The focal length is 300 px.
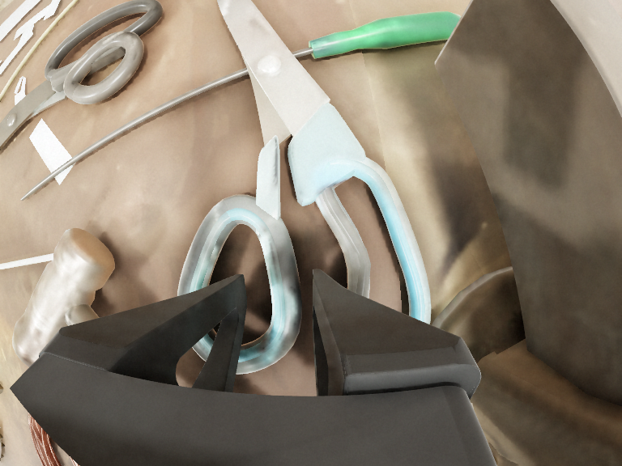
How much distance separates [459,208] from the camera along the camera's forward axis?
0.124 metres

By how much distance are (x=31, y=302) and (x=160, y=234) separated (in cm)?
7.2

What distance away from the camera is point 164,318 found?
5.4 cm

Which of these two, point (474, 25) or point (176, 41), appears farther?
point (176, 41)

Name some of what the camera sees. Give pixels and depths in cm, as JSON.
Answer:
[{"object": "thin pale yellow rod", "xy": [69, 7], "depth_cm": 13.8}, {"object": "dark grey scissors", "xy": [53, 91], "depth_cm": 12.3}, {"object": "white paper strip", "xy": [51, 145], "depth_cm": 12.5}, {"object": "thin white strip", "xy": [12, 264], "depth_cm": 11.3}, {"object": "green-handled screwdriver", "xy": [326, 45], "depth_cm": 11.9}]

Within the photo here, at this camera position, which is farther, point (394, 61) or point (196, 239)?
point (394, 61)

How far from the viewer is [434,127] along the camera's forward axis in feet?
0.423

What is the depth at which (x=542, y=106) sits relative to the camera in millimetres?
55

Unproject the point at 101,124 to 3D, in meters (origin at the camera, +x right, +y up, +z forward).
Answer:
(-0.114, 0.059, 0.126)

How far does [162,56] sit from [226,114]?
0.062 meters

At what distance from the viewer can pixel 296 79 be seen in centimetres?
11.5

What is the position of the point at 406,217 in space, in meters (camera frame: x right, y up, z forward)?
(0.036, 0.006, 0.108)

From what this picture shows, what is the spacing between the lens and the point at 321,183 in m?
0.109

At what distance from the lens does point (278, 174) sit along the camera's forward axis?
0.362 ft

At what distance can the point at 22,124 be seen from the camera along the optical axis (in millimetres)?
124

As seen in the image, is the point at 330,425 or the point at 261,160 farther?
the point at 261,160

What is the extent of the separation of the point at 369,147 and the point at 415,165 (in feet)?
0.075
